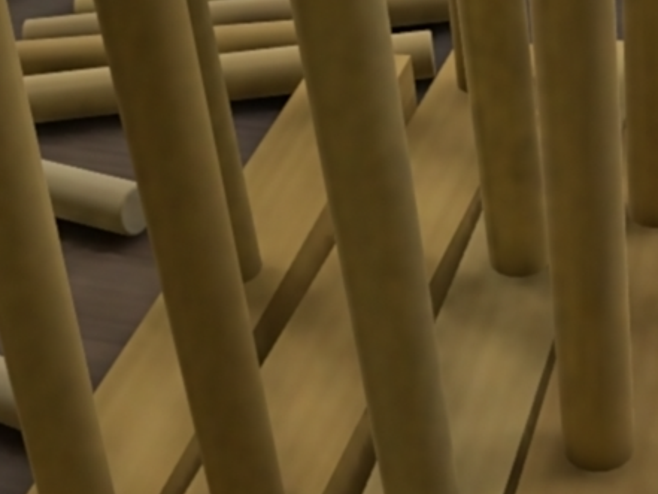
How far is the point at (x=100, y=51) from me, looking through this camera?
32.8 centimeters.
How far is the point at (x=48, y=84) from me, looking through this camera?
31.8 centimeters.
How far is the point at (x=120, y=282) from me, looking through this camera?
27.7 centimeters.
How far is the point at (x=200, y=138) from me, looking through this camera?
17.2 centimeters.
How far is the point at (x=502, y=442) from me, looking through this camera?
21.0 centimeters.
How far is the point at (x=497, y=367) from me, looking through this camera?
22.2 centimeters.
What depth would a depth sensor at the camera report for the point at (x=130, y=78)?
16.6 centimeters.
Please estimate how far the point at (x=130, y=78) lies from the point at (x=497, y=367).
7.9 centimeters.
